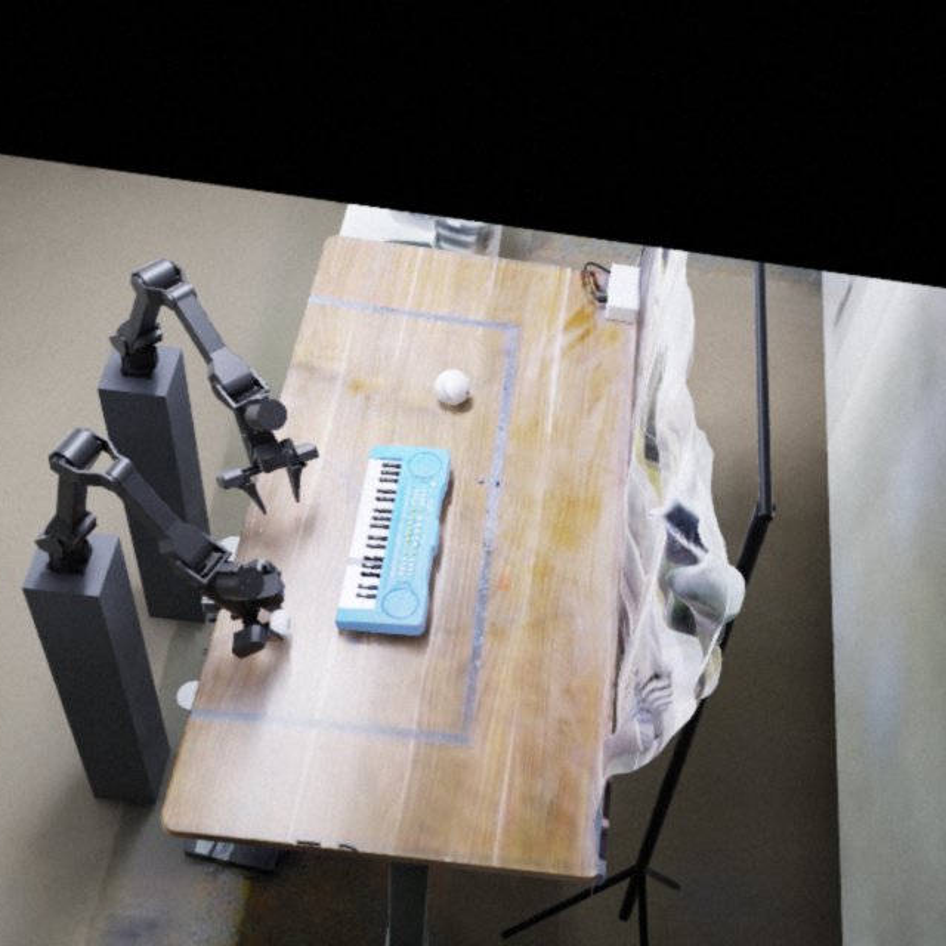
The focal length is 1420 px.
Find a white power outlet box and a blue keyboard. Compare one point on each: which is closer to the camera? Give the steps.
White power outlet box: pixel (628, 287), depth ≈ 323.9 cm
Blue keyboard: pixel (411, 495), depth ≈ 279.3 cm
Depths: 279.3 < 323.9
Answer: blue keyboard
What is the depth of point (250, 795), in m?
2.416
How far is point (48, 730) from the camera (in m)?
3.380
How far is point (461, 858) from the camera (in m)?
2.390
